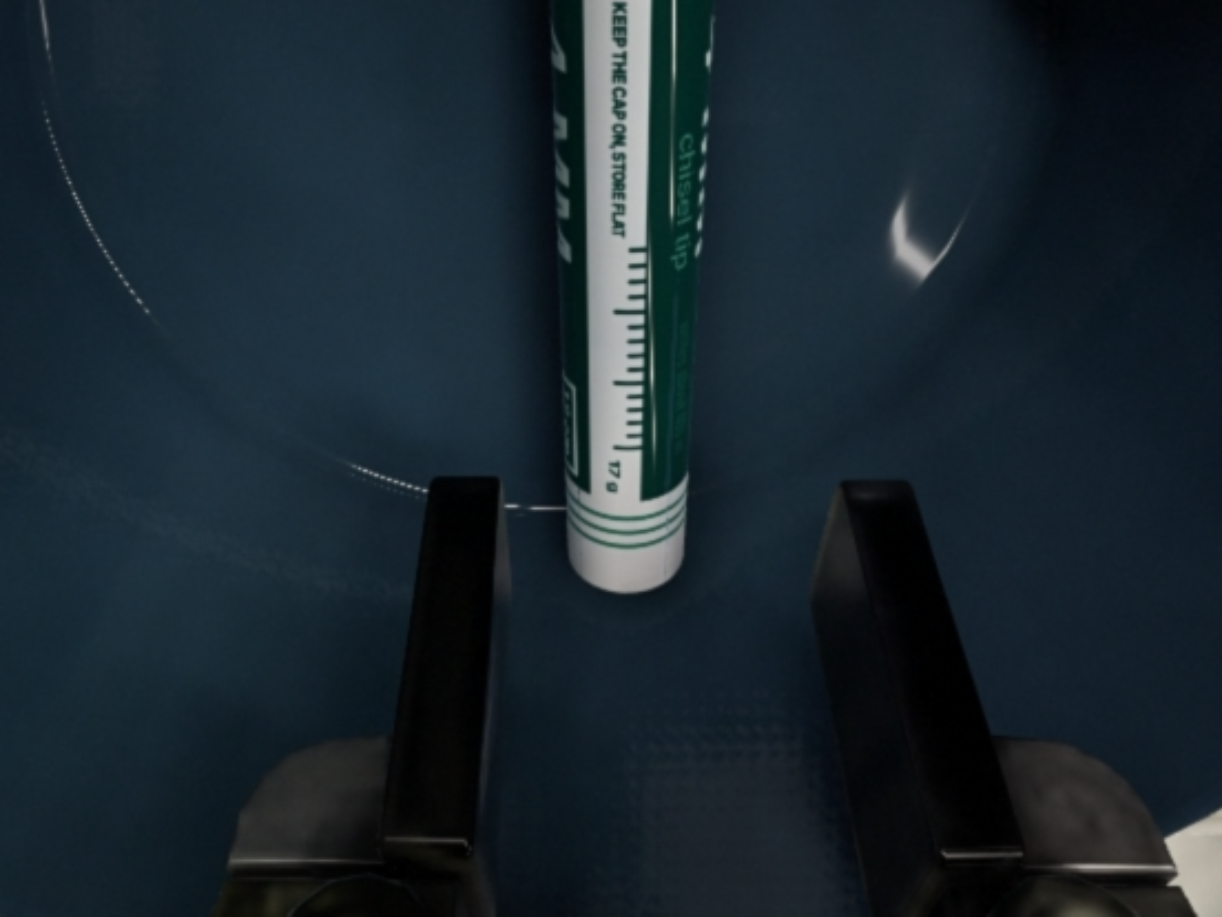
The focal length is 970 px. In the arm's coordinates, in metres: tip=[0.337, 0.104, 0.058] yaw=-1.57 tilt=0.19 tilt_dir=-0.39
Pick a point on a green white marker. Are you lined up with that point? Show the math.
Green white marker: pixel (625, 415)
Where the gripper would land: (641, 413)
Error right in the picture ≈ -0.002 m
Error up in the picture ≈ 0.000 m
Picture right, in the arm's axes = (cos(yaw), sin(yaw)) = (cos(-1.57), sin(-1.57)) = (0.001, -1.000)
Picture up, in the arm's axes = (-sin(yaw), cos(yaw)) = (1.000, 0.001)
Move = error right * picture right + error up * picture up = -0.002 * (0.001, -1.000) + 0.000 * (1.000, 0.001) = (0.000, 0.002) m
Target = tip + move = (0.337, 0.104) + (0.000, 0.002) = (0.337, 0.106) m
Distance to move = sqrt(0.000^2 + 0.002^2) = 0.002 m
Lined up (within 0.02 m)? 0.002 < 0.02, so yes
